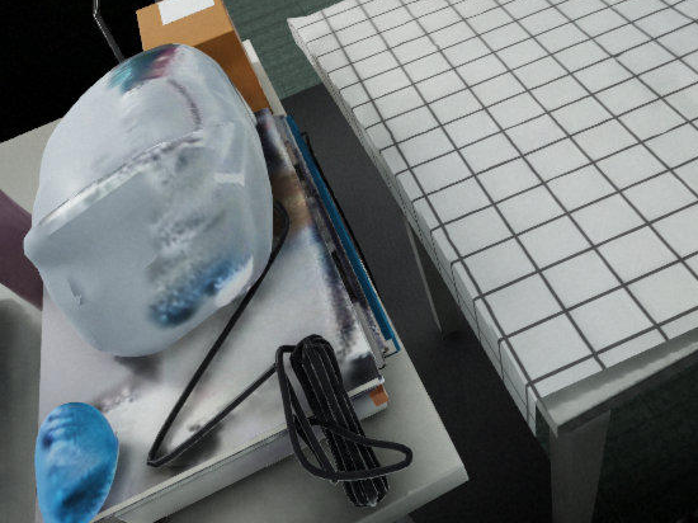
- width of the white plastic bag in scene (cm): 17
- distance from camera to the white plastic bag (cm): 33
